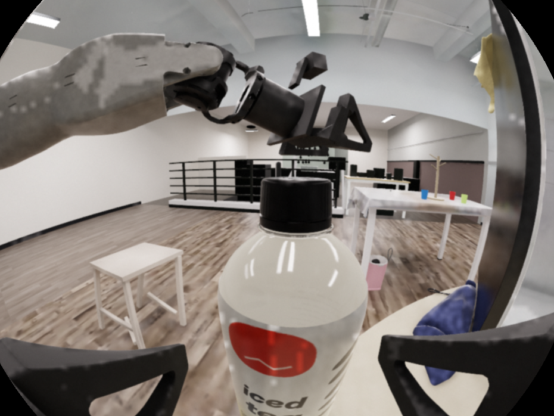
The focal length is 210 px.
depth of the clear plastic drink bottle near (289, 303)
[meters] Round it.
=> The clear plastic drink bottle near (289, 303) sits about 0.07 m away.
the depth at the navy blue cloth near (451, 322) (meters)? Round it.
=> The camera is 0.21 m from the navy blue cloth near (451, 322).
What's the depth of the yellow cloth near (490, 110) in this frame (meters)? Round it.
=> Looks like 0.22 m.
Give me the depth of the spot at pixel (180, 313). [meters] Round it.
=> The camera is 1.11 m from the spot at pixel (180, 313).
closer to camera: the spot at pixel (60, 323) or the spot at pixel (503, 224)?
=> The spot at pixel (503, 224), by the look of it.
What distance is the spot at pixel (97, 340) from the camera at (meters)? Round it.
=> Somewhere near 0.80 m.
depth of the spot at pixel (211, 297)
[meters] Round it.
=> 1.47 m from the camera.
